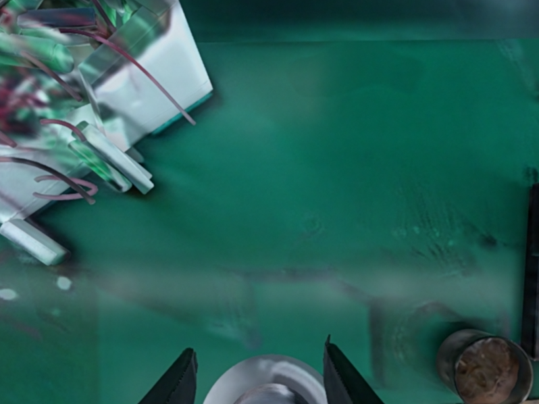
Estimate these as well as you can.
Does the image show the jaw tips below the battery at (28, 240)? yes
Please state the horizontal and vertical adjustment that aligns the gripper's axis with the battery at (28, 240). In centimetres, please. left by 21.1 centimeters and down by 1.2 centimeters
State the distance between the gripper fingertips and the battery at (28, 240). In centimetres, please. ~24.5 centimeters
